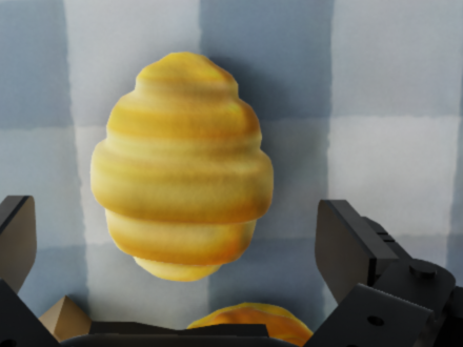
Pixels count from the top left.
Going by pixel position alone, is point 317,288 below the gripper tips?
yes

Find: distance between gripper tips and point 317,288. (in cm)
around 10.3 cm

